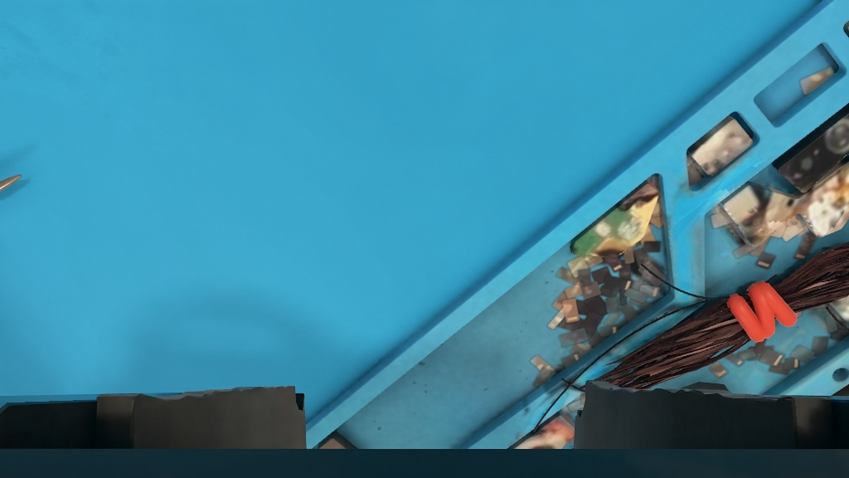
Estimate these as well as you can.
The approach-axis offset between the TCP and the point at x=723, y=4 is 8.6 cm.
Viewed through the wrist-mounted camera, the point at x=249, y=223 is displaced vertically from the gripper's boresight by 1.3 cm up.
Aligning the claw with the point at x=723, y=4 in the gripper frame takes 6.6 cm right and 6.6 cm up.
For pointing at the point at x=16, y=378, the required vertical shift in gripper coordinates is down.
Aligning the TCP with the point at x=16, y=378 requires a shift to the left.
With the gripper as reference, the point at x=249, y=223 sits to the left.
